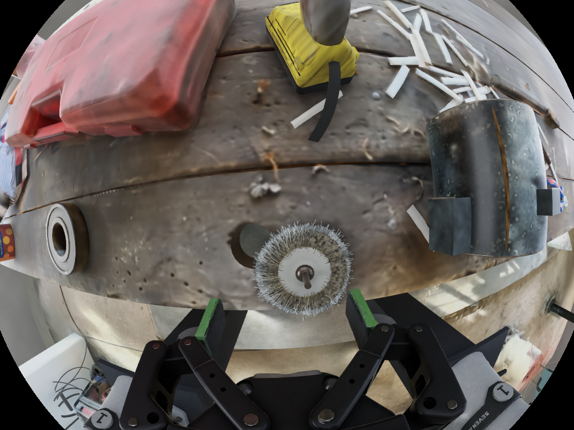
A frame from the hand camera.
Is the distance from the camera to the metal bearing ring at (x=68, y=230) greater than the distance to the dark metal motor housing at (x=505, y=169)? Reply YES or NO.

YES

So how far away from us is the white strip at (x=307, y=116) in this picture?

0.206 m

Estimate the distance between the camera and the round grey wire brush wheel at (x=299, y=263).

0.203 m

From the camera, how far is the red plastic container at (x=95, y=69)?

0.117 m

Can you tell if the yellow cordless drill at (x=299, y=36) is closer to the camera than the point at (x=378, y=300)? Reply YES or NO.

YES

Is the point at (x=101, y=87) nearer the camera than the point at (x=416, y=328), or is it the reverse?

the point at (x=416, y=328)

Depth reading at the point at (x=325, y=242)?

0.203 m

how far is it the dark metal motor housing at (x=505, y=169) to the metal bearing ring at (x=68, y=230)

0.484 m

